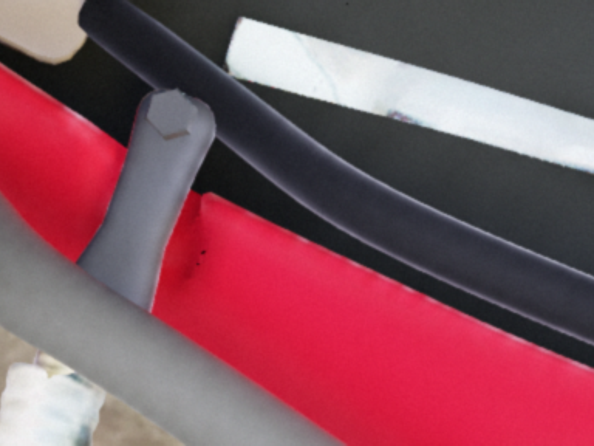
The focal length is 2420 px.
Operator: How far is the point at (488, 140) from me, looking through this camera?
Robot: Roughly 538mm.
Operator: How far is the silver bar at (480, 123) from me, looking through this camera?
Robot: Roughly 539mm.
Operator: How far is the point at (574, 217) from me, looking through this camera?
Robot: Roughly 531mm.
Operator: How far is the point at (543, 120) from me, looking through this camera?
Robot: Roughly 535mm.
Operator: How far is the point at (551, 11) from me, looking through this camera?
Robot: Roughly 538mm.
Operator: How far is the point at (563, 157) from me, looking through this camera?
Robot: Roughly 532mm.
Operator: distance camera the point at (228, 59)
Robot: Maybe 558mm.
